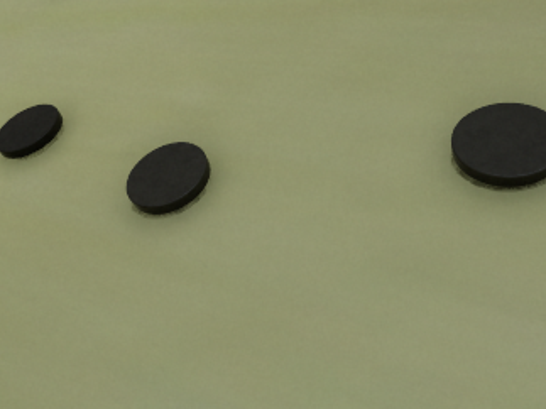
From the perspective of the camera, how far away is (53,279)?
11.3 centimetres

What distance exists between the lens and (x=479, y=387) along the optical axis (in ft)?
0.26

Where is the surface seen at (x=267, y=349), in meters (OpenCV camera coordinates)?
(-0.001, 0.023, 0.090)

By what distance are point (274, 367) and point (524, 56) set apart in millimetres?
83

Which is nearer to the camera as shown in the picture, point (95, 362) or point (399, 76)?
point (95, 362)

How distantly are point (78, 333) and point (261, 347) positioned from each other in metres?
0.04

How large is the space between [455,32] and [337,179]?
5.1cm

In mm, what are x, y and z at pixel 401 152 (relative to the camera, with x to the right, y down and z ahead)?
(25, -11, 109)

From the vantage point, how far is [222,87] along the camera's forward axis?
0.459 feet

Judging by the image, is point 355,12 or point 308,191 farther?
point 355,12

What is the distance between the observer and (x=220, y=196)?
0.377 feet

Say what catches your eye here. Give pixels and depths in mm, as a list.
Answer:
- dark round disc [509,141]: 98 mm

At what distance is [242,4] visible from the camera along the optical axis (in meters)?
0.17

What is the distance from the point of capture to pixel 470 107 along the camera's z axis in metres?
0.11

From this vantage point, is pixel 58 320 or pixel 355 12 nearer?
pixel 58 320

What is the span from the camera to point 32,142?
0.464 feet

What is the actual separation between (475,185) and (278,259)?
38 mm

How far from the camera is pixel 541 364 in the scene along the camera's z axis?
3.07 inches
